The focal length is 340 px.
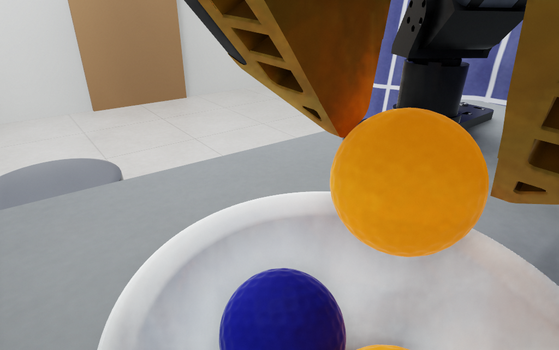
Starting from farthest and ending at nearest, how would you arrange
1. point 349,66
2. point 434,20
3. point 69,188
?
point 69,188
point 434,20
point 349,66

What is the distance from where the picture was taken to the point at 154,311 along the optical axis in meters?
0.093

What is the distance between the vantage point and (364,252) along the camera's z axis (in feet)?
0.438

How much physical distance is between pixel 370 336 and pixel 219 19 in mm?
116

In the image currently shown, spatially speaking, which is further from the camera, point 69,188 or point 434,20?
point 69,188

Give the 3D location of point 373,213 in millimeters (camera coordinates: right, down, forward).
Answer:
(21, 9, 78)

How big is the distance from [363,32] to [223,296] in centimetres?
9.5

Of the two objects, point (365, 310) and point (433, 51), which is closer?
point (365, 310)

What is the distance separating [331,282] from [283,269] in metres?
0.036

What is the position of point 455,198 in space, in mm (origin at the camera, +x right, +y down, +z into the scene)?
(37, 5, 73)

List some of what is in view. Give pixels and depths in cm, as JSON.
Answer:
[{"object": "orange golf ball", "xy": [427, 159], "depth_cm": 7.3}]

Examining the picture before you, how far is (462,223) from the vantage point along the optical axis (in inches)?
3.00

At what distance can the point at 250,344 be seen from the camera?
0.294 ft

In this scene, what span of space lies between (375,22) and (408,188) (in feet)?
0.144

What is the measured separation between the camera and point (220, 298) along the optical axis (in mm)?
120

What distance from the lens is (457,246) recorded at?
113 millimetres

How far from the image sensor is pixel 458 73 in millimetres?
329

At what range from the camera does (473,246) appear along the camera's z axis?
10.9cm
